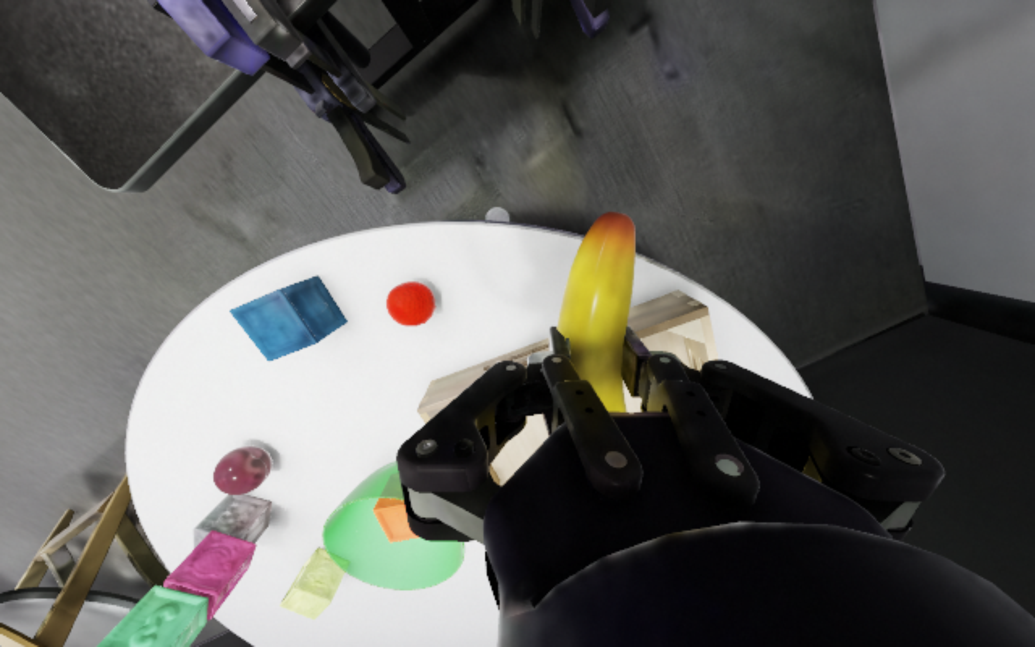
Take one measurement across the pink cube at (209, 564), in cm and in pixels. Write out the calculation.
Actual size ≈ 6.5 cm
Edge pixels: (191, 551), (235, 584)
Size in pixels = sqrt((235 - 191)^2 + (584 - 551)^2) = 55 px
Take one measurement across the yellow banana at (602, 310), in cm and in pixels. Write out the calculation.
Actual size ≈ 3.2 cm
Edge pixels: (560, 308), (628, 312)
Size in pixels = sqrt((628 - 560)^2 + (312 - 308)^2) = 68 px
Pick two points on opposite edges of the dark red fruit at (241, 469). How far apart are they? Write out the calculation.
Actual size ≈ 5.2 cm
Edge pixels: (226, 454), (258, 486)
Size in pixels = sqrt((258 - 226)^2 + (486 - 454)^2) = 45 px
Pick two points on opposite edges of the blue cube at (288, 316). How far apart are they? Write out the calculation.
Actual size ≈ 5.5 cm
Edge pixels: (276, 289), (302, 349)
Size in pixels = sqrt((302 - 276)^2 + (349 - 289)^2) = 65 px
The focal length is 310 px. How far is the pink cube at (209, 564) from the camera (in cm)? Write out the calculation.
Depth = focal length * actual size / size in pixels = 310 * 6.5 / 55 = 36.6 cm
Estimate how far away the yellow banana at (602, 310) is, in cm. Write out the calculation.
Depth = focal length * actual size / size in pixels = 310 * 3.2 / 68 = 14.6 cm
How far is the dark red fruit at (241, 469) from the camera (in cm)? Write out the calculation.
Depth = focal length * actual size / size in pixels = 310 * 5.2 / 45 = 35.8 cm
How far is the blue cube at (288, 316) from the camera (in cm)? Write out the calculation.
Depth = focal length * actual size / size in pixels = 310 * 5.5 / 65 = 26.2 cm
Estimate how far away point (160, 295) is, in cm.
109.8
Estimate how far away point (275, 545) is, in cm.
46.1
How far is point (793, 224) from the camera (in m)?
0.973
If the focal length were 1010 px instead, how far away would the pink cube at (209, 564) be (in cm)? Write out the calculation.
Depth = focal length * actual size / size in pixels = 1010 * 6.5 / 55 = 119.4 cm
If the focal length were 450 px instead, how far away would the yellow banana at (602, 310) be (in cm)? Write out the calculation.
Depth = focal length * actual size / size in pixels = 450 * 3.2 / 68 = 21.2 cm
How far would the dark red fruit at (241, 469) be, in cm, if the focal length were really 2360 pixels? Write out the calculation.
Depth = focal length * actual size / size in pixels = 2360 * 5.2 / 45 = 272.7 cm
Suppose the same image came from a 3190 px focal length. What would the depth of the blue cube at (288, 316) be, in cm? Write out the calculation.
Depth = focal length * actual size / size in pixels = 3190 * 5.5 / 65 = 269.9 cm
